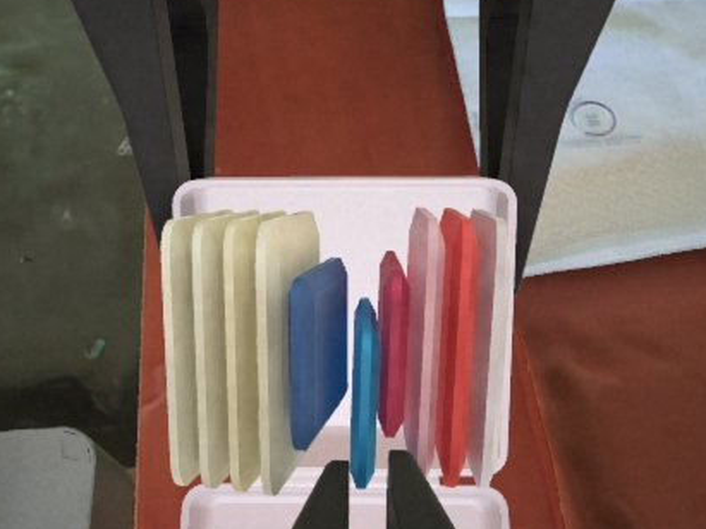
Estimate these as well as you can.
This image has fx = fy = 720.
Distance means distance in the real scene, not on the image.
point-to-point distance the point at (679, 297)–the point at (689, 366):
3.4 centimetres.
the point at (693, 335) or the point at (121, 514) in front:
The point at (693, 335).
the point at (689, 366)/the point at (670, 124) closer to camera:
The point at (689, 366).
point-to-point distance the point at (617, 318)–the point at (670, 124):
12.6 centimetres.
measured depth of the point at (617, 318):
34.9 centimetres.
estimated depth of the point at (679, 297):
35.0 centimetres.
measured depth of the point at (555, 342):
34.2 centimetres.
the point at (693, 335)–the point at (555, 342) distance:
6.5 centimetres.
